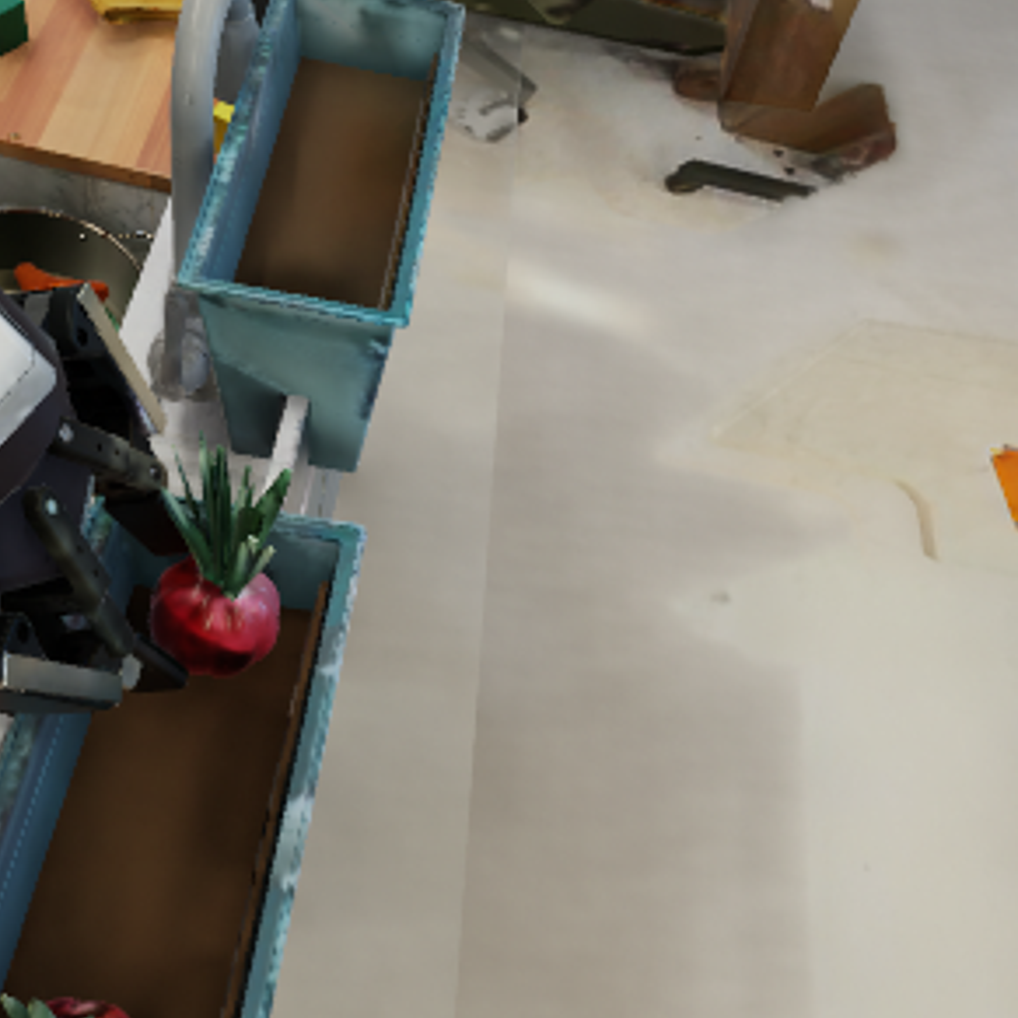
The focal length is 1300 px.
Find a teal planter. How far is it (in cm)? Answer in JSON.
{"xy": [323, 169], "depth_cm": 68.5}
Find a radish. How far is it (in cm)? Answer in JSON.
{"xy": [190, 620], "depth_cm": 47.0}
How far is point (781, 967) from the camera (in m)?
1.273
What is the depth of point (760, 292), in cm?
185.4
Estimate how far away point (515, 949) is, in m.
1.218
